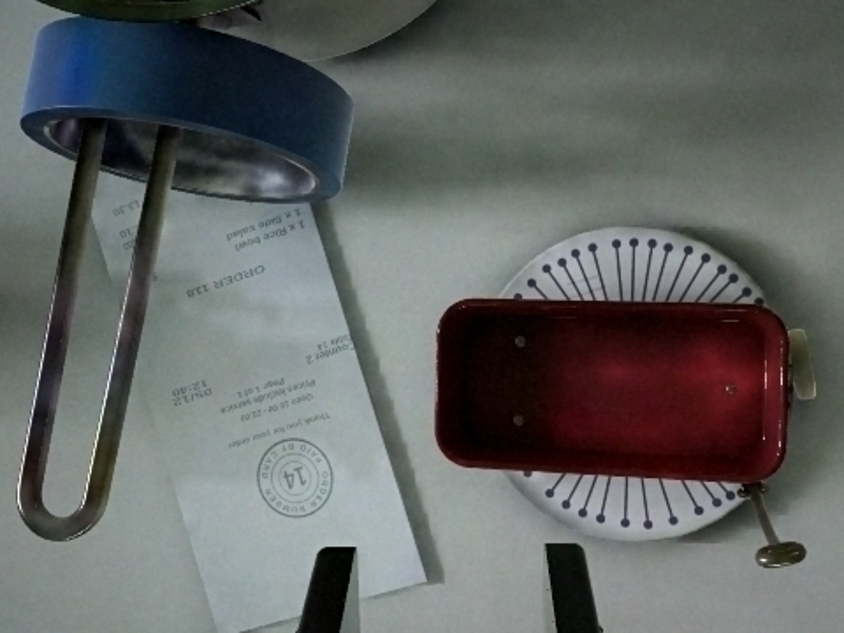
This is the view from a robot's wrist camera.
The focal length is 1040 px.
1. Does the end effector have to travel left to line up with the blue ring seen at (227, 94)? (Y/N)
Y.
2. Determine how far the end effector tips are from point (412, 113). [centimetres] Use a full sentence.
Measured from the fingertips, point (412, 113) is 21.4 centimetres away.
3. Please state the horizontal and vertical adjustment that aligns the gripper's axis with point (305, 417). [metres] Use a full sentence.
Aligning the claw with point (305, 417) in the end effector's frame takes 0.055 metres to the left and 0.050 metres down.
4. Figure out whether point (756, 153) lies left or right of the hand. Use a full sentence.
To reach point (756, 153), the hand has to go right.
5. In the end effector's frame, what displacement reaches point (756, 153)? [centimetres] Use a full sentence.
In the end effector's own frame, reaching point (756, 153) takes a move of 9.6 centimetres to the right, 4.3 centimetres up and 18.1 centimetres forward.
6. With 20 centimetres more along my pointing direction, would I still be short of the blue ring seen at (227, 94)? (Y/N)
N.
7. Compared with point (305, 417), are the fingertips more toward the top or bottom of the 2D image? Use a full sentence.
The fingertips are nearer the bottom of the 2D image than point (305, 417).
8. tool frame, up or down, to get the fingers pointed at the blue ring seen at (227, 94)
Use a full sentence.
For pointing at the blue ring seen at (227, 94), the required vertical shift in the tool frame is up.
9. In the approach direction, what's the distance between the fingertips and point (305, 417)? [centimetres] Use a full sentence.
Point (305, 417) lies ahead of the gripper tips, along the gripper axis, by 17.9 centimetres.
